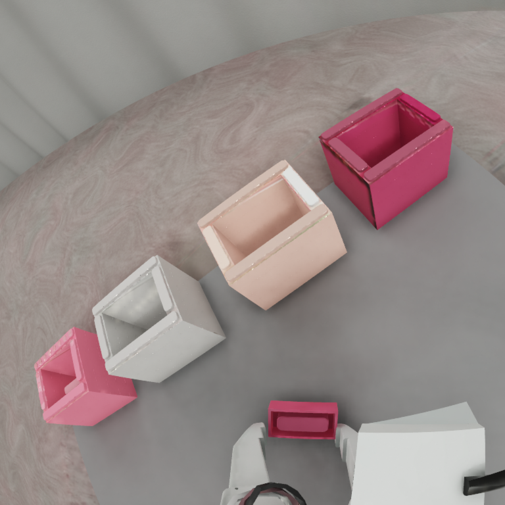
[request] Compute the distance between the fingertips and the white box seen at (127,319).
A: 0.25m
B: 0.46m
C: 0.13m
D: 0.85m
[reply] C
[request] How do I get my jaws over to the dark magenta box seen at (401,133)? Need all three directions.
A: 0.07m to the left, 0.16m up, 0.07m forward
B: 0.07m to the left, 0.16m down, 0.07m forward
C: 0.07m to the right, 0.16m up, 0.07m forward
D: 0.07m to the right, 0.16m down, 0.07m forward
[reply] C
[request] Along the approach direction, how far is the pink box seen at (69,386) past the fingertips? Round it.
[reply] 0.02m
